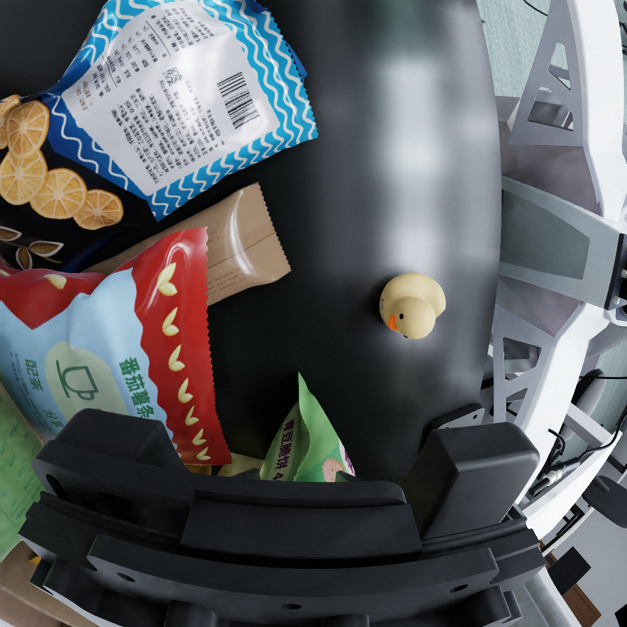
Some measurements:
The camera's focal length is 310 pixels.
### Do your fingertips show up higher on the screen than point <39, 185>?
no

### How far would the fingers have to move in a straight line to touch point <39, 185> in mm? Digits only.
190

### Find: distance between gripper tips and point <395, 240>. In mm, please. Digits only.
162

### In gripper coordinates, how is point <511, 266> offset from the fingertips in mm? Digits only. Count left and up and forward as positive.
-291, +59, +266

